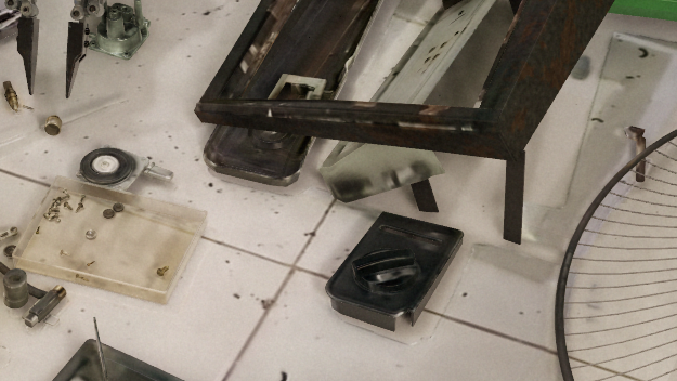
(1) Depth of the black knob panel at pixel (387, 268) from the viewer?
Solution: Approximately 139 centimeters.
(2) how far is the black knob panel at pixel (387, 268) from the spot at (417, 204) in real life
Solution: Approximately 9 centimeters.
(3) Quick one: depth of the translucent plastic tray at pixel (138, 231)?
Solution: Approximately 145 centimeters.
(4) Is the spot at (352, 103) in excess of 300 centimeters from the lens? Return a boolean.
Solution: False
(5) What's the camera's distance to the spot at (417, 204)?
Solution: Approximately 146 centimeters.
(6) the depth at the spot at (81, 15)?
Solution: Approximately 149 centimeters.
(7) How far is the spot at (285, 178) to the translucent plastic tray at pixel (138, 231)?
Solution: Approximately 12 centimeters.
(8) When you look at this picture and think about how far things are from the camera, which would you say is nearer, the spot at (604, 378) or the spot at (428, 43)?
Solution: The spot at (604, 378).
